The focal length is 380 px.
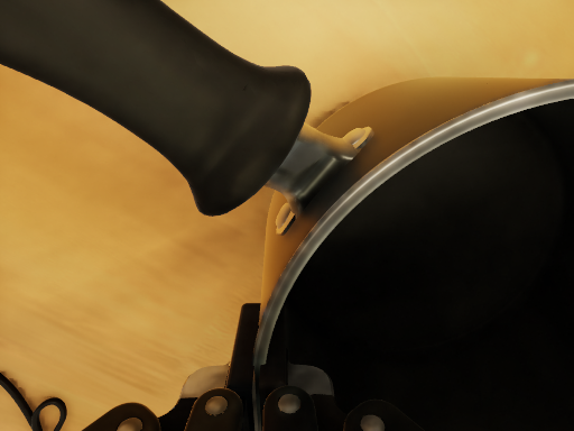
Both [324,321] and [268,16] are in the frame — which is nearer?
[268,16]

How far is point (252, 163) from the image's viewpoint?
79 mm

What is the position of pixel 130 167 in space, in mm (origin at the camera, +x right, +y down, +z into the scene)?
(-86, -26, 208)

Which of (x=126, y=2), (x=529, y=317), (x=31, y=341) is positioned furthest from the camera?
(x=31, y=341)

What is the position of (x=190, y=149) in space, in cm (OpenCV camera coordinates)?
(-2.0, -1.3, 7.6)

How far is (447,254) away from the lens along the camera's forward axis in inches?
8.04

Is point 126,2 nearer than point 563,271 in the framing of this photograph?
Yes

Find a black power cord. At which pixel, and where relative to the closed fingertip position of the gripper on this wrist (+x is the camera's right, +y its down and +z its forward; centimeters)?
(9,387), offset (-18.7, 8.3, 13.1)

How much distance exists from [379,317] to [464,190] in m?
0.09

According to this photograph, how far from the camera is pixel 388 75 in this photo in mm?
191

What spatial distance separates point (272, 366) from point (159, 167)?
0.14 metres

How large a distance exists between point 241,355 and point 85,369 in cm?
21.8

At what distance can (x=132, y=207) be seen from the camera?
8.55 inches

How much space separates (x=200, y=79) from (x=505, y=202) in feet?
0.59

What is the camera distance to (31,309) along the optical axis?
24.4cm

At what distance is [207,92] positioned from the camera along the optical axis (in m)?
0.07

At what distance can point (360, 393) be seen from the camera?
191 millimetres

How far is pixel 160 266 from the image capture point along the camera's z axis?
0.23 metres
